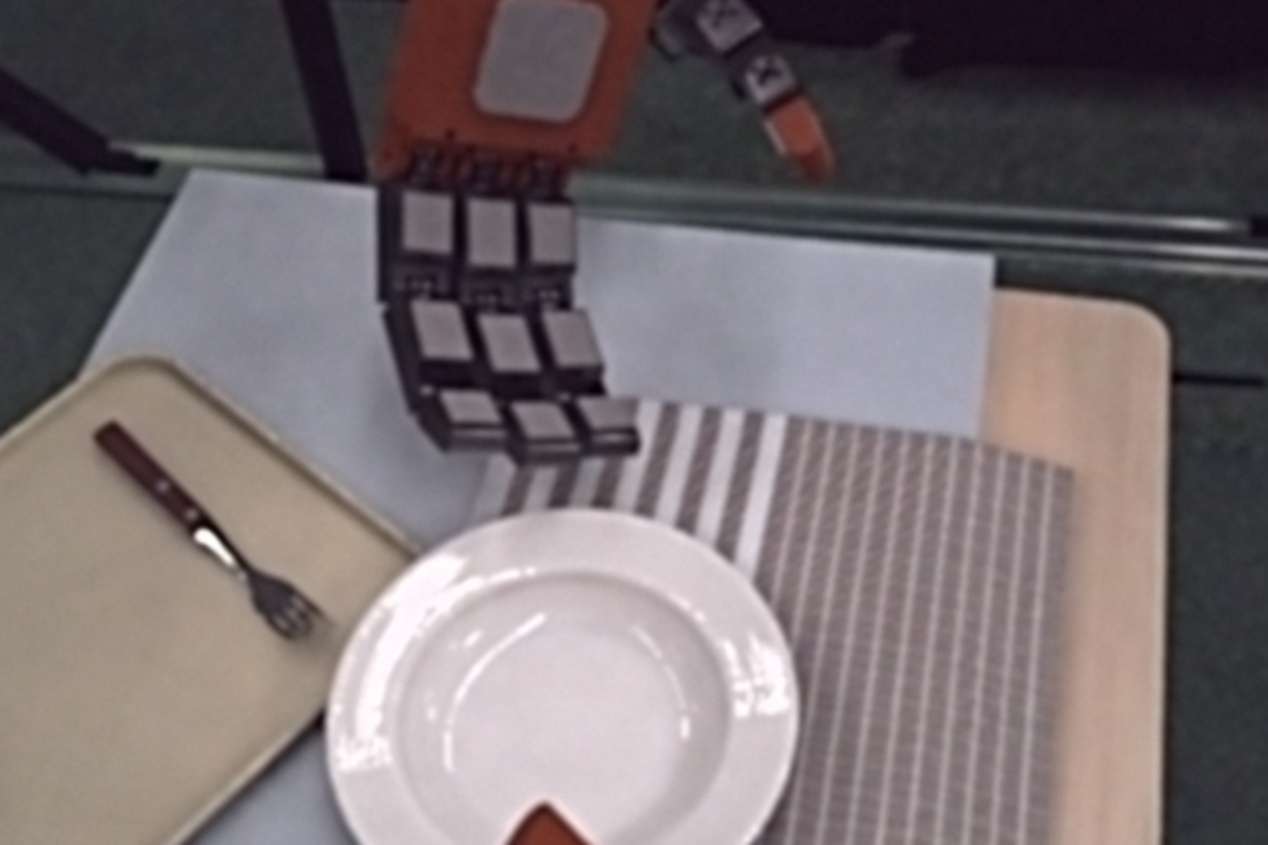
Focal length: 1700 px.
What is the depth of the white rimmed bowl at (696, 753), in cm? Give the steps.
True size ≈ 21.2 cm
Edges: (332, 682), (793, 753)
Size in the image = √((793 − 332)² + (753 − 682)²) = 466 px
Distance = focal length × true size / size in the image = 1700 × 21.2 / 466 = 77.3 cm
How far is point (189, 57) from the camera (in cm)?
223.7
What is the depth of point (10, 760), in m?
0.816
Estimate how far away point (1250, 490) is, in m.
1.616
